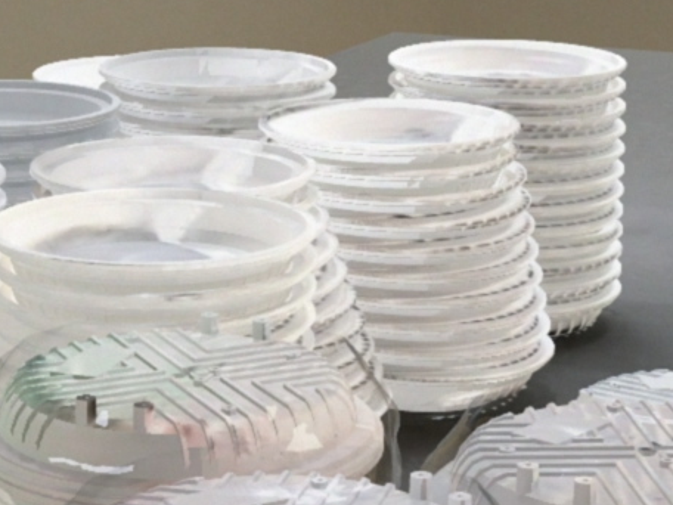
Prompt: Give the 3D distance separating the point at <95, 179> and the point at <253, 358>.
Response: 0.46 m.

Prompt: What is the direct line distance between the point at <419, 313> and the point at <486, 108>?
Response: 0.18 m.

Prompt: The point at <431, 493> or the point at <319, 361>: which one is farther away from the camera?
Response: The point at <319, 361>.

